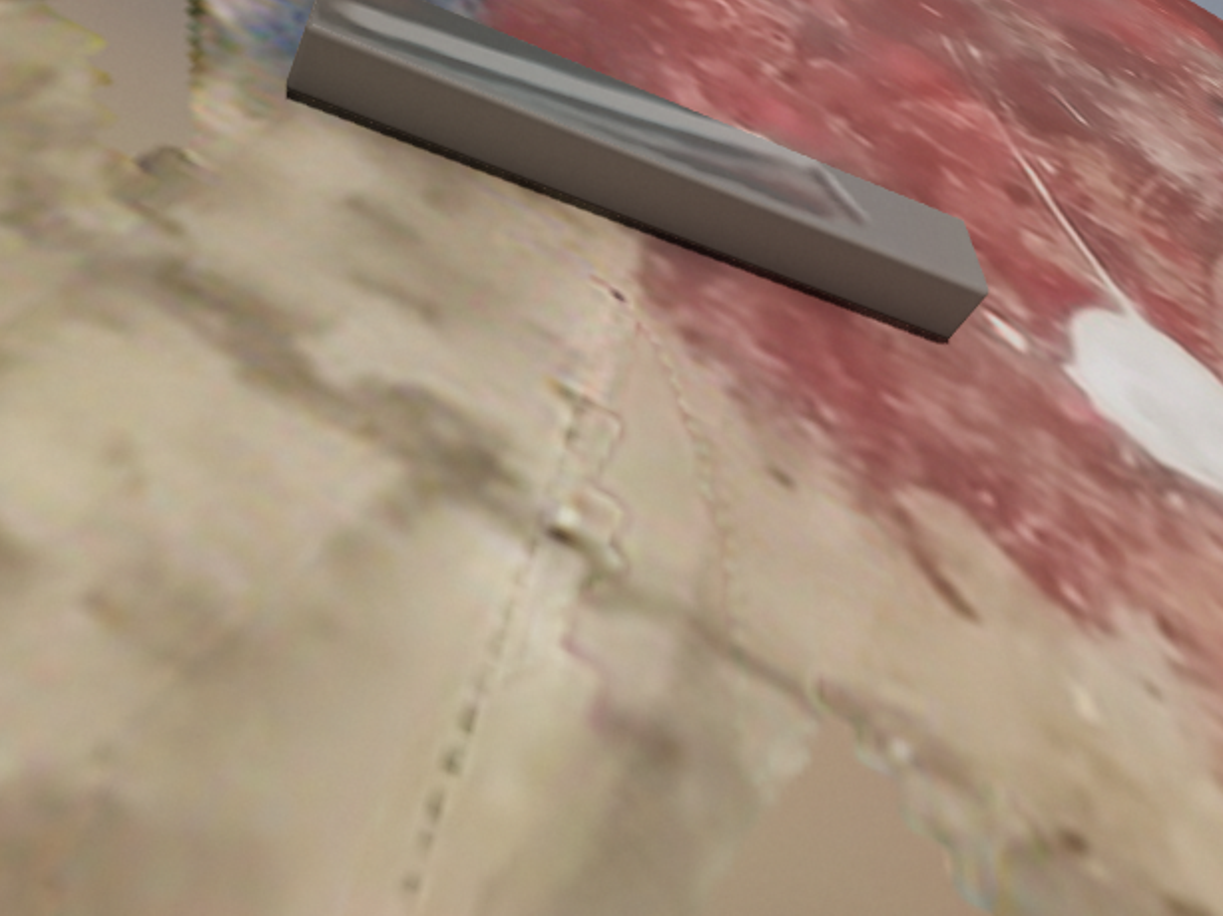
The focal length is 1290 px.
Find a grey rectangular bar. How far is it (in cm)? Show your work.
Location: (807, 200)
Endpoints: (306, 25), (985, 296)
Apparent size = √((985 − 306)² + (296 − 25)²) = 731 px
True size ≈ 6.1 cm
Depth = focal length × true size / apparent size = 1290 × 6.1 / 731 = 10.8 cm
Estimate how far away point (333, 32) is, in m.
0.096
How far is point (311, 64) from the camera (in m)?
0.098
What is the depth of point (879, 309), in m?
0.112
